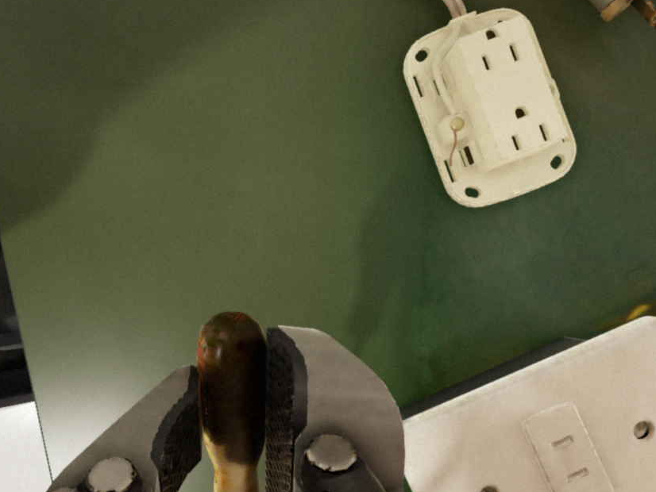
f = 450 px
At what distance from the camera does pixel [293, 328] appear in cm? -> 9.7
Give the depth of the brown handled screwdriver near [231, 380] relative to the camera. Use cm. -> 10.2
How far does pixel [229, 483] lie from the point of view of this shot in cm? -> 11.9
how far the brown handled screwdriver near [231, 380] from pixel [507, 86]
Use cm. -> 18.7
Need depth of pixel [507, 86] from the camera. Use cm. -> 22.3
